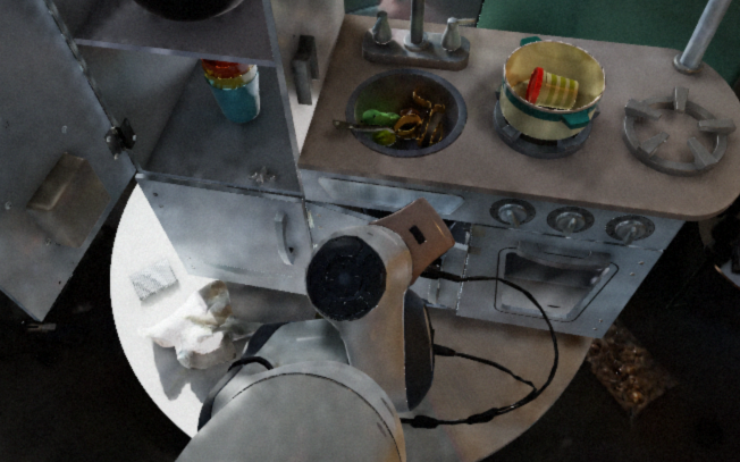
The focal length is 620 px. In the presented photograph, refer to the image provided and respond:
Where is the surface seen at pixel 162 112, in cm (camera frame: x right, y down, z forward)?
(-31.5, -18.0, 94.3)

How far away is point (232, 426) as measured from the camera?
0.886ft

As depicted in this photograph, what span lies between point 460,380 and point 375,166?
1.600 ft

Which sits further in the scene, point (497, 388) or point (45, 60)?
point (497, 388)

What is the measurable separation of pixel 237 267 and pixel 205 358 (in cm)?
16.6

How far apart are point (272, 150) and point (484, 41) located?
0.355 m

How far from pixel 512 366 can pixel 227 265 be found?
538mm

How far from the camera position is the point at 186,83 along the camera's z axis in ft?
3.300

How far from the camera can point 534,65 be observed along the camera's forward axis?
0.818 metres

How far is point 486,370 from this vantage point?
3.633 ft

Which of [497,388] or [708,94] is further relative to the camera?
[497,388]

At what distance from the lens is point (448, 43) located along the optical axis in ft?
2.844

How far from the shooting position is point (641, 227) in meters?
0.777

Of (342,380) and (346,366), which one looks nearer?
(342,380)

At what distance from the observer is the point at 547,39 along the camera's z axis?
917mm

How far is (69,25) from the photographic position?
0.697m

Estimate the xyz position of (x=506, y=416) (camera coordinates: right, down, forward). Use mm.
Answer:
(235, 317, 1063)
